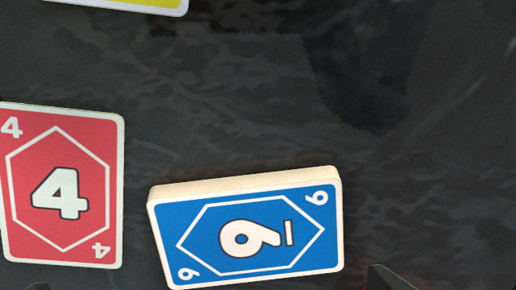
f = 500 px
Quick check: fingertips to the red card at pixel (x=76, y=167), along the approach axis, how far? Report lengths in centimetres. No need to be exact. approx. 11 centimetres
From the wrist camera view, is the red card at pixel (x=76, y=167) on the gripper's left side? yes
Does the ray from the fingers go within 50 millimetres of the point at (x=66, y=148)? no
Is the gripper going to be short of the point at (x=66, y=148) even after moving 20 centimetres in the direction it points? no
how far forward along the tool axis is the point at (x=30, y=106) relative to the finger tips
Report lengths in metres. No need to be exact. approx. 0.11 metres
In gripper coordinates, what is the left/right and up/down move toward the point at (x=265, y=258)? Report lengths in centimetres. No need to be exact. 2 centimetres right and 7 centimetres down
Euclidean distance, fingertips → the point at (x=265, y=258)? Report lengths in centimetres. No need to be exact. approx. 13 centimetres
